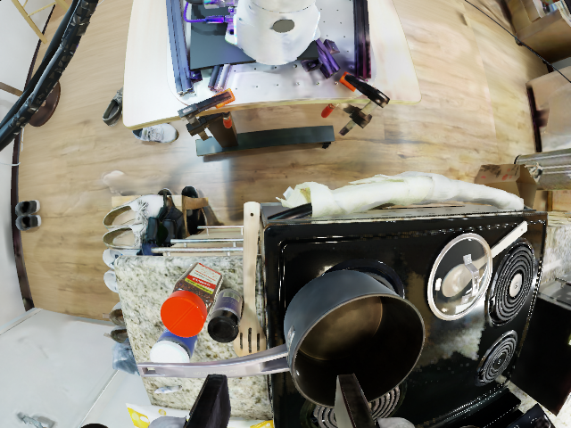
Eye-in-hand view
The off-center distance of the cream towel near (392, 186) from the gripper centerline is 0.20 metres right.
Aligning the TCP with the black pot near (315, 349) requires a shift to the right.
Along where the gripper points, the separation between its tips and the black pot near (315, 349) is 0.29 metres.
The remaining forward travel before the fingers are even with the point at (278, 242) is 0.28 metres.
Right now, the wooden slotted spatula near (248, 252) is 0.33 metres from the gripper tips.
Lining up the fingers on the point at (278, 242) means moving them 0.01 metres left and 0.04 metres up.
